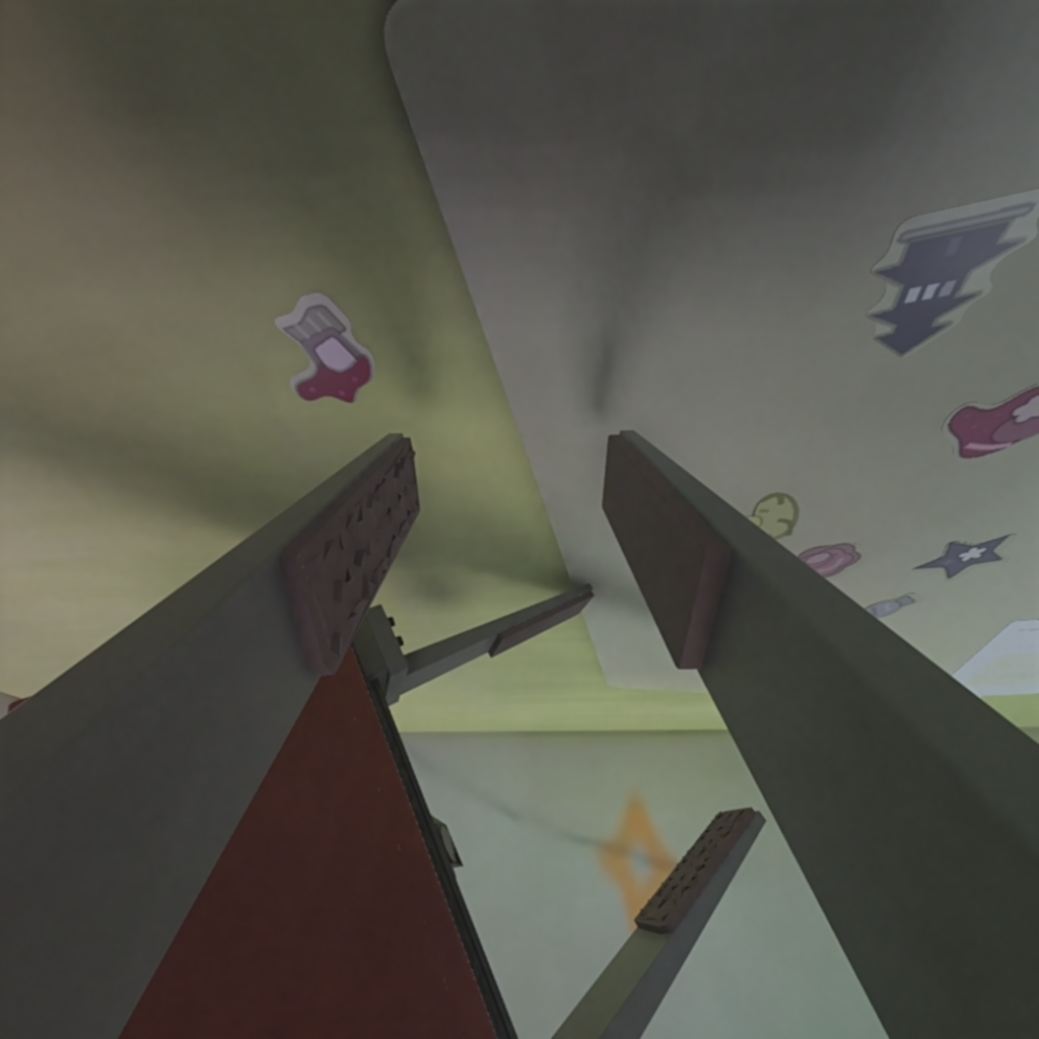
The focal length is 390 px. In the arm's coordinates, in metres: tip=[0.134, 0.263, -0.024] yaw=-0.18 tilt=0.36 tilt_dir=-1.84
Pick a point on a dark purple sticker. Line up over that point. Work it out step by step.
Dark purple sticker: pixel (942, 252)
Spot straight below the gripper: (516, 402)
Gap right in the image ~ 0.090 m
Gap up in the image ~ 0.041 m
Image right, in the arm's axes = (cos(yaw), sin(yaw)) = (cos(-0.18), sin(-0.18)) = (0.984, -0.179)
Image up, in the arm's axes = (-sin(yaw), cos(yaw)) = (0.179, 0.984)
Move = gap right * image right + gap up * image up = 0.090 * (0.984, -0.179) + 0.041 * (0.179, 0.984) = (0.096, 0.024) m
New position = tip + move = (0.134, 0.263) + (0.096, 0.024) = (0.230, 0.287) m
Length of the move = sqrt(0.096**2 + 0.024**2) = 0.099 m
Already lined up (within 0.02 m)? 0.099 >= 0.02, so no
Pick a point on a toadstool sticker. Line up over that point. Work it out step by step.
Toadstool sticker: pixel (334, 352)
Spot straight below the gripper: (516, 402)
Gap right in the image ~ -0.053 m
Gap up in the image ~ 0.014 m
Image right, in the arm's axes = (cos(yaw), sin(yaw)) = (cos(-0.18), sin(-0.18)) = (0.984, -0.179)
Image up, in the arm's axes = (-sin(yaw), cos(yaw)) = (0.179, 0.984)
Move = gap right * image right + gap up * image up = -0.053 * (0.984, -0.179) + 0.014 * (0.179, 0.984) = (-0.050, 0.023) m
New position = tip + move = (0.134, 0.263) + (-0.050, 0.023) = (0.084, 0.286) m
Length of the move = sqrt((-0.050)**2 + 0.023**2) = 0.055 m
Already lined up (within 0.02 m)? 0.055 >= 0.02, so no
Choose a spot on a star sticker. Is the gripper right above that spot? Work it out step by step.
Star sticker: pixel (952, 569)
Spot straight below the gripper: (516, 402)
Gap right in the image ~ 0.169 m
Gap up in the image ~ -0.062 m
Image right, in the arm's axes = (cos(yaw), sin(yaw)) = (cos(-0.18), sin(-0.18)) = (0.984, -0.179)
Image up, in the arm's axes = (-sin(yaw), cos(yaw)) = (0.179, 0.984)
Move = gap right * image right + gap up * image up = 0.169 * (0.984, -0.179) + (-0.062) * (0.179, 0.984) = (0.155, -0.091) m
New position = tip + move = (0.134, 0.263) + (0.155, -0.091) = (0.289, 0.172) m
Length of the move = sqrt(0.155**2 + (-0.091)**2) = 0.180 m
Lined up (within 0.02 m)? 0.180 >= 0.02, so no
